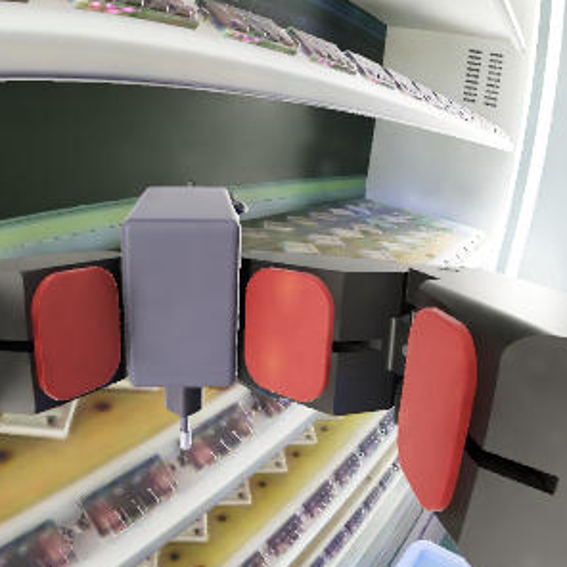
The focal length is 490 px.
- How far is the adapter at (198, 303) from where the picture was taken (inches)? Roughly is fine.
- 5 inches
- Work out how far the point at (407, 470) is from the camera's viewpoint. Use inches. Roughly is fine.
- 3 inches
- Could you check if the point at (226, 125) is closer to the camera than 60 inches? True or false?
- true
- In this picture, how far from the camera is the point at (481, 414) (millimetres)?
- 66 millimetres
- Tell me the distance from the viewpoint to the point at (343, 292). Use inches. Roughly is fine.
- 5 inches
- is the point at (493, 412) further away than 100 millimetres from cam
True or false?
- false
